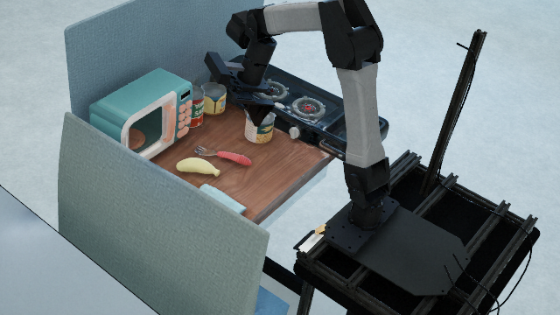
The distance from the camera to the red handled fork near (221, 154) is 151 cm.
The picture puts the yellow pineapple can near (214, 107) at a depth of 162 cm.
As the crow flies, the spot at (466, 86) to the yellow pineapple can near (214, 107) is 60 cm.
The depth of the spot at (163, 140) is 149 cm.
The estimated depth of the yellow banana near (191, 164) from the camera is 145 cm.
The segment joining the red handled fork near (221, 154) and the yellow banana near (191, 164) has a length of 9 cm.
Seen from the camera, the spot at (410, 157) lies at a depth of 161 cm.
